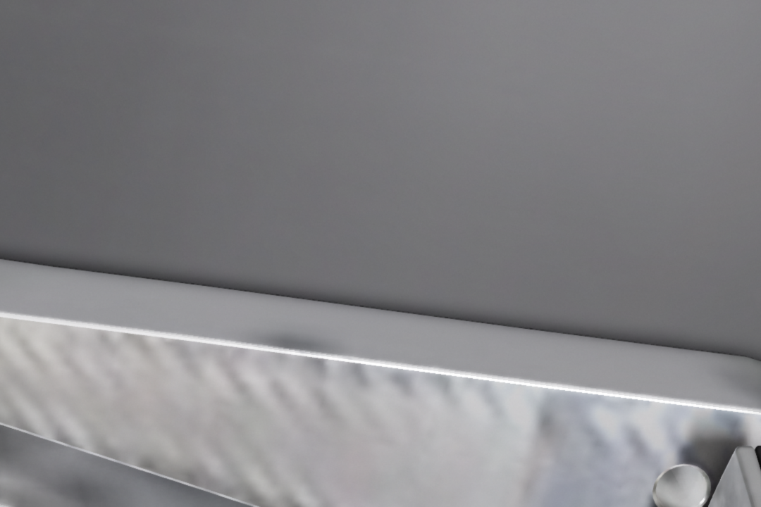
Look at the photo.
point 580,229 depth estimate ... 138 millimetres.
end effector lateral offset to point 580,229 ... Right: 30 millimetres.
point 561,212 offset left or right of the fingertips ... Right: 27 millimetres.
